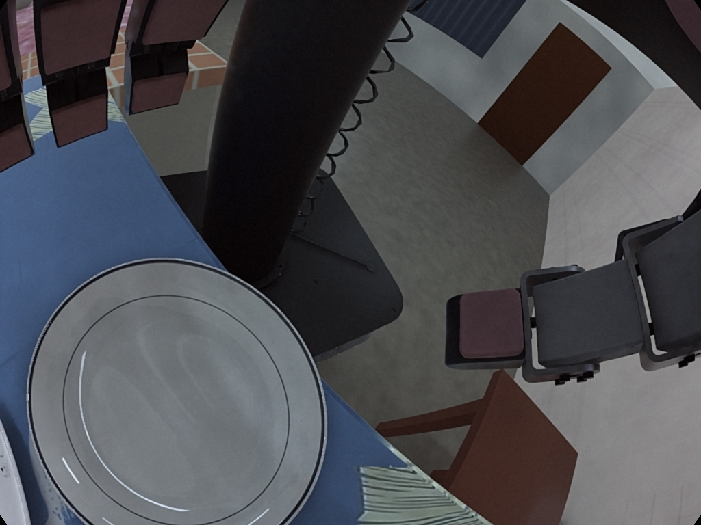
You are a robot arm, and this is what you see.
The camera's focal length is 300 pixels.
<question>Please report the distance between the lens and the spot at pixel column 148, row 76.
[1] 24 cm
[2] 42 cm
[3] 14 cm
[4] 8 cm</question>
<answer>4</answer>
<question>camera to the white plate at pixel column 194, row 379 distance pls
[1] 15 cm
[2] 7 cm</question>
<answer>1</answer>
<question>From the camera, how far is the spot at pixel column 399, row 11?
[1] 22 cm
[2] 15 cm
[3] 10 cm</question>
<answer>1</answer>
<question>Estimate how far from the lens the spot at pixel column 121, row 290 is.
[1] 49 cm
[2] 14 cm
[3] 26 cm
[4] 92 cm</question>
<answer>2</answer>
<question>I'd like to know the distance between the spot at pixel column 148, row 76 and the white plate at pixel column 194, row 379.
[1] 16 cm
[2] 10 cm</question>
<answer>1</answer>
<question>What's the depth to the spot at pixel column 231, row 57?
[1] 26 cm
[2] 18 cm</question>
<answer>1</answer>
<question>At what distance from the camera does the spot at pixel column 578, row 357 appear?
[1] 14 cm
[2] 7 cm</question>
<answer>2</answer>
